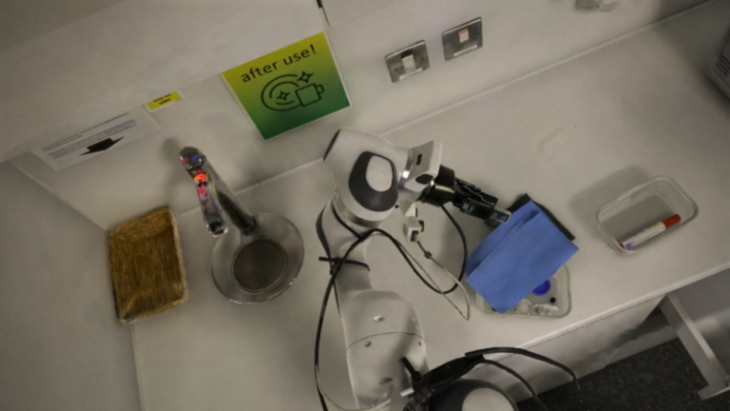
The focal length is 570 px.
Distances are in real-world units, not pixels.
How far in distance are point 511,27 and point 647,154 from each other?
396mm

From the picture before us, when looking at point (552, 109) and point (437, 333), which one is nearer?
point (437, 333)

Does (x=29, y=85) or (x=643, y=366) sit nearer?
(x=29, y=85)

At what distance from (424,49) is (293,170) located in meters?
0.426

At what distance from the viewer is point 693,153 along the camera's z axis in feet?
3.895

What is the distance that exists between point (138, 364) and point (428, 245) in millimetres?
668

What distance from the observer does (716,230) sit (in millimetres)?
1106

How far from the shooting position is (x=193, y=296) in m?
1.262

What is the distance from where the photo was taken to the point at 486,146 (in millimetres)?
1292

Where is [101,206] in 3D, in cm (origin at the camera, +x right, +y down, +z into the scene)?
(-57.9, 0.3, 124.6)

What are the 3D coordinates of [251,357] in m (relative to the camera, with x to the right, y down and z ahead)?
(-0.234, 0.313, 1.172)

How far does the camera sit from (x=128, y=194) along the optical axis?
124.2 centimetres

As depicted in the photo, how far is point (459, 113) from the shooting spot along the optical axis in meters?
1.346

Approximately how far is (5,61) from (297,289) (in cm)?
76.1

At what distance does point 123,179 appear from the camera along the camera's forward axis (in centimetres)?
119.5

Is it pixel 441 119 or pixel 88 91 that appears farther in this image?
pixel 441 119

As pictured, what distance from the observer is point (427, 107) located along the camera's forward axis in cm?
133.5
